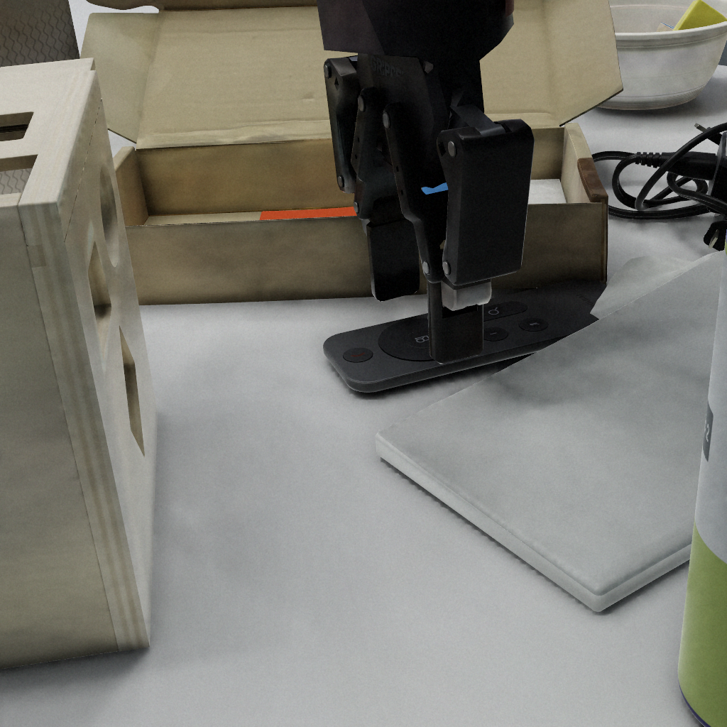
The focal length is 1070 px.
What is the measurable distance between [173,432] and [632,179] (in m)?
0.355

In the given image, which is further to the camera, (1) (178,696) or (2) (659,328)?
(2) (659,328)

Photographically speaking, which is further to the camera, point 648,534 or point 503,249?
point 503,249

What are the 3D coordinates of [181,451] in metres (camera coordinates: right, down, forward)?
(-0.071, 0.034, 0.416)

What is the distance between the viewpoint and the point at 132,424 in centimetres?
37.5

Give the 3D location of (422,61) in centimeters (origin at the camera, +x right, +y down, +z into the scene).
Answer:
(2.1, -10.7, 37.7)

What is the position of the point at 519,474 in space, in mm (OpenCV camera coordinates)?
(54, 38, 369)

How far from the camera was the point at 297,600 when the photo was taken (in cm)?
33.7

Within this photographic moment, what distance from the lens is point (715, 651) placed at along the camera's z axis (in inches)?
10.53

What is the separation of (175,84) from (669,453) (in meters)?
0.404

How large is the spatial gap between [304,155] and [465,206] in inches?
10.65

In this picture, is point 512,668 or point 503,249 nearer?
point 512,668

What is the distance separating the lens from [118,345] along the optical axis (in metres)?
0.340

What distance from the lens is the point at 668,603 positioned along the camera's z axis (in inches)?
12.82

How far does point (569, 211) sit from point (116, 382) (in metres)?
0.258

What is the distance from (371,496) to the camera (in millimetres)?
383

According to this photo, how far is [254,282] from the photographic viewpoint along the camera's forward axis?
1.723 feet

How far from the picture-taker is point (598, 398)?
0.409 meters

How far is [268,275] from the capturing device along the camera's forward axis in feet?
1.716

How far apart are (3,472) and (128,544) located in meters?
0.041

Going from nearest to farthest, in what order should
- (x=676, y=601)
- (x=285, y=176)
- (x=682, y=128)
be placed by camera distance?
1. (x=676, y=601)
2. (x=285, y=176)
3. (x=682, y=128)

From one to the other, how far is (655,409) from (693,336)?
53 mm

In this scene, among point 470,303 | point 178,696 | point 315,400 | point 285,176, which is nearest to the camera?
point 178,696
